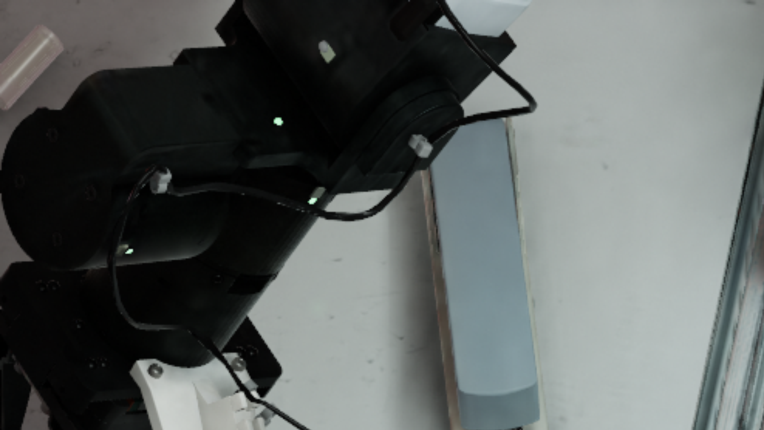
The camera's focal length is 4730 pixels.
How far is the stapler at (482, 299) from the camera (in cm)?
197.1
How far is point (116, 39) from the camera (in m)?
2.012
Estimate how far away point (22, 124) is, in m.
1.662
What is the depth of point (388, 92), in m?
1.664
